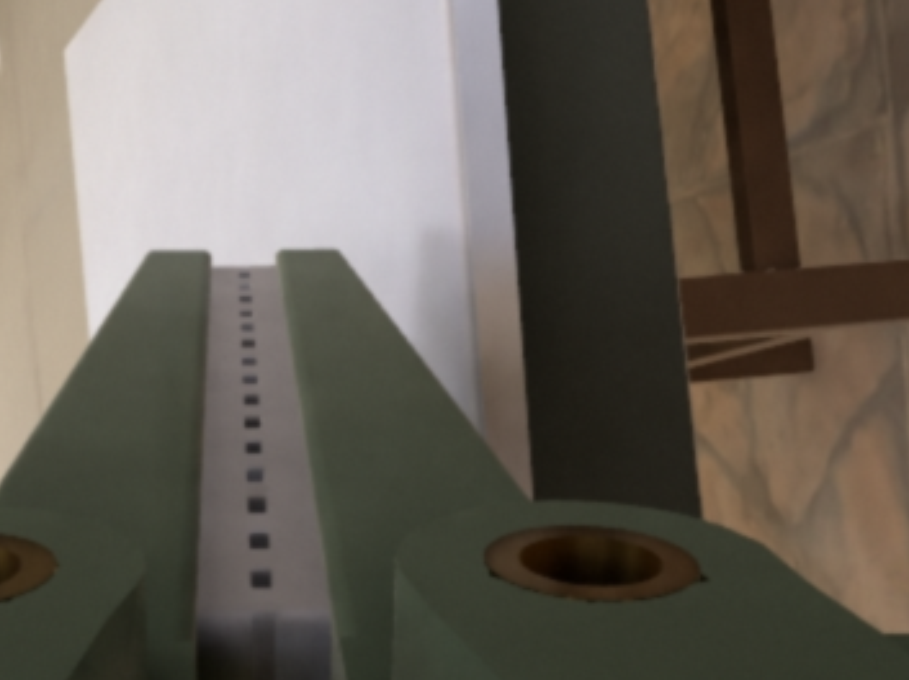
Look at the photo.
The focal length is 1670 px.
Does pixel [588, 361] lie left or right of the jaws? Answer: Right.
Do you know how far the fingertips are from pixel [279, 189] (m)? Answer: Something like 0.045m.
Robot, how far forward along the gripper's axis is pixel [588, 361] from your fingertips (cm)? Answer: 3.4cm more.
